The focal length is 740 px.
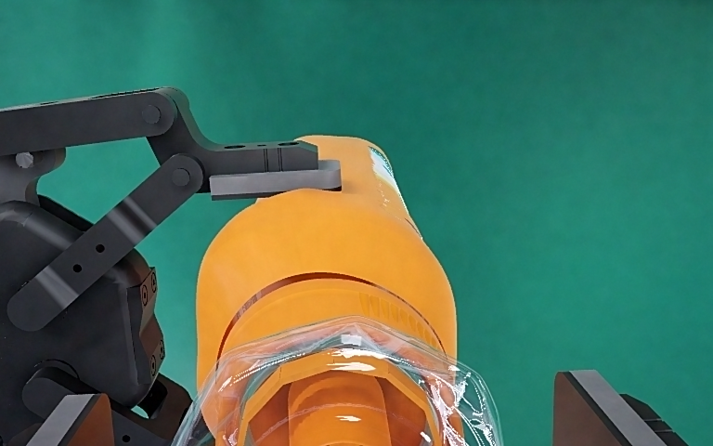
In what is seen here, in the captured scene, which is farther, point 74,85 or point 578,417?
point 74,85

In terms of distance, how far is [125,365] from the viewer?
0.223 m

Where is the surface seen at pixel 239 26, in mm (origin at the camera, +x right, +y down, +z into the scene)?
(-85, -143, 538)

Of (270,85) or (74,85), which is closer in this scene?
(270,85)

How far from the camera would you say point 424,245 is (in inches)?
7.72

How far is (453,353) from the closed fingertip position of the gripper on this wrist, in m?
0.044

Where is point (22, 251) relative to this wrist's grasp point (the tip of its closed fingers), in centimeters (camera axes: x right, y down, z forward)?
(-9.2, -3.0, 6.4)

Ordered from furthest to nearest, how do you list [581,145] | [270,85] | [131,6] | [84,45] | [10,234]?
[84,45]
[131,6]
[270,85]
[581,145]
[10,234]

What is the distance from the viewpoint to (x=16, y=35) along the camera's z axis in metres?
0.709

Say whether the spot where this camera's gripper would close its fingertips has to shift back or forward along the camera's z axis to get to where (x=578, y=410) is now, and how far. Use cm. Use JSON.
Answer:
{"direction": "back", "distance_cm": 1.9}

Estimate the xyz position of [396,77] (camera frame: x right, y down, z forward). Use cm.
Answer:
(2.6, -9.2, 46.9)

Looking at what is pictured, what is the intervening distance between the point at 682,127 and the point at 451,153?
134 millimetres

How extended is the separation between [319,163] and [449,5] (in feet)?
0.818

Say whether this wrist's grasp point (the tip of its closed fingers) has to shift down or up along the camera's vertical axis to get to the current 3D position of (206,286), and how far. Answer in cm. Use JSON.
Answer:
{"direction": "up", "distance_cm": 2.3}

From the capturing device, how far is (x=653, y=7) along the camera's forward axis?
0.373 meters

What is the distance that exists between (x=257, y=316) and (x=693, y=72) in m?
0.295

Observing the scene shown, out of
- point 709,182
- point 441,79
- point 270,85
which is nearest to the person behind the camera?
point 709,182

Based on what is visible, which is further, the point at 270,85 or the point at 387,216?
the point at 270,85

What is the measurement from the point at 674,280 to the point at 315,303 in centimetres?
29.5

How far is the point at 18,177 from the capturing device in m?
0.215

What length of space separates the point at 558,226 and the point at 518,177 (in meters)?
0.036

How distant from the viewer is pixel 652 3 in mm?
373

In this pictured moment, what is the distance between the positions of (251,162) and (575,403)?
118mm

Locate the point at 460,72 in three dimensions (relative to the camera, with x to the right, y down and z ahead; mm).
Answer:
(62, -90, 443)

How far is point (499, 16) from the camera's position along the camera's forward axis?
1.381 feet

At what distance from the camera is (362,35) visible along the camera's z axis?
478mm

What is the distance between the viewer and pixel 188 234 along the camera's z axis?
619mm
